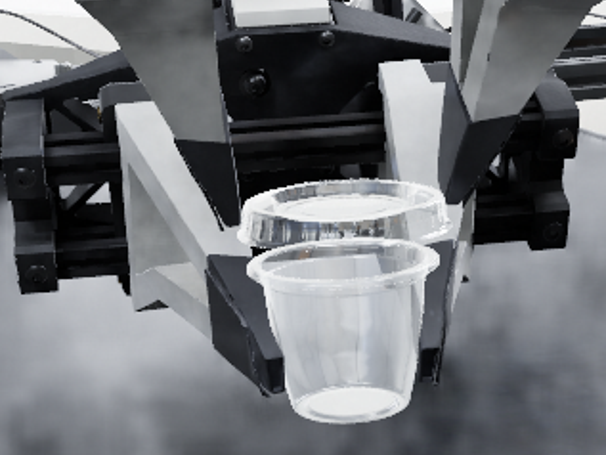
true distance the clear plastic cup @ (x=350, y=341) to the clear plastic lid @ (x=371, y=201) (centimetres): 3.2
depth to the clear plastic cup @ (x=350, y=341) (centimetres): 35.0
nearest to cam (the spot at (x=329, y=41)|the clear plastic lid @ (x=371, y=201)): clear plastic lid @ (x=371, y=201)
